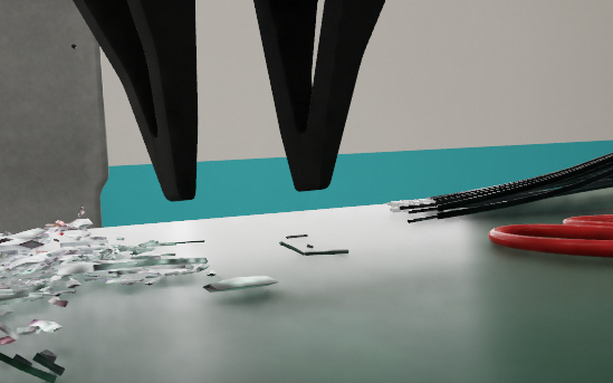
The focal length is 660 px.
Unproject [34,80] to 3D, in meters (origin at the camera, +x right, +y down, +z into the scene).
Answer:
(-0.246, -0.100, 0.588)

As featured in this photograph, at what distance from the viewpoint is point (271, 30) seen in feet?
0.608

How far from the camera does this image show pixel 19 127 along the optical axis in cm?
58.4

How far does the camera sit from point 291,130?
174mm

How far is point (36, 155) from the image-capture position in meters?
0.590

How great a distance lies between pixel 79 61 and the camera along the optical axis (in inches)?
23.75

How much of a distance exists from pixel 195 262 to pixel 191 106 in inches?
2.43

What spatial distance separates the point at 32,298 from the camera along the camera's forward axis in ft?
0.511

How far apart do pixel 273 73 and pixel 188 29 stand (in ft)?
0.178

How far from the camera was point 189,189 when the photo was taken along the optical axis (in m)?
0.144

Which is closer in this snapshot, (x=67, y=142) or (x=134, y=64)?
(x=134, y=64)

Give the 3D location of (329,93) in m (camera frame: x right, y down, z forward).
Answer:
(0.006, -0.023, 0.156)

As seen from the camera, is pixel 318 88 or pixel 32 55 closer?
pixel 318 88

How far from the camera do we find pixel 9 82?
58.0 cm

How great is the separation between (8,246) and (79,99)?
0.438 metres

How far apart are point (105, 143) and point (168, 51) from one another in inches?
20.17

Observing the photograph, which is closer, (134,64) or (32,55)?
(134,64)
